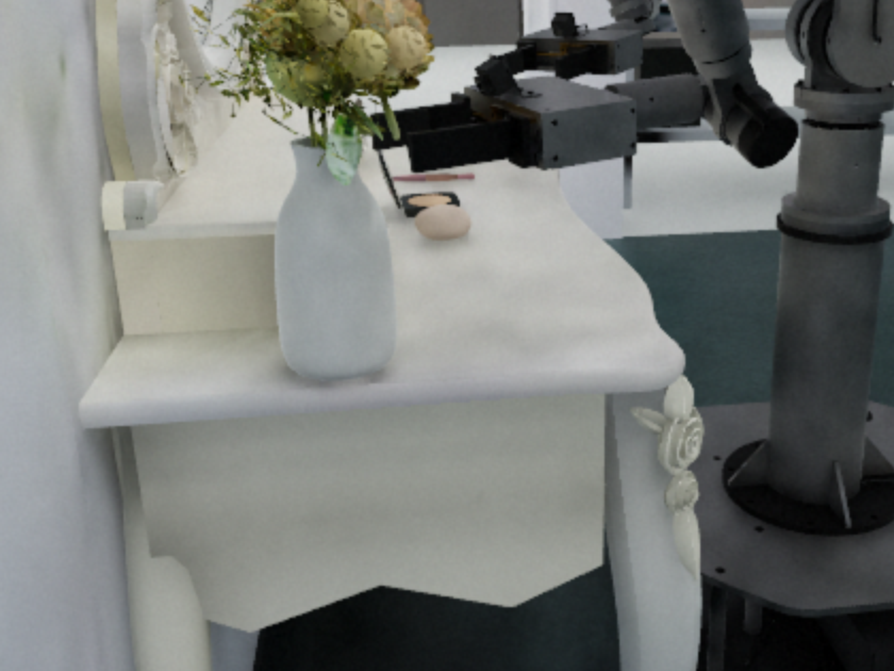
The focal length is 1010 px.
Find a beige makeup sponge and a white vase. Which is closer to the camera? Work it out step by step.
Beige makeup sponge: pixel (448, 228), depth: about 108.5 cm
White vase: pixel (316, 260), depth: about 72.5 cm
Comparison: 72.5 < 108.5
Answer: white vase
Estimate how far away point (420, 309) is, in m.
0.91
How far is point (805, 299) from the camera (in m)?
1.29
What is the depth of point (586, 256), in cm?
104.5
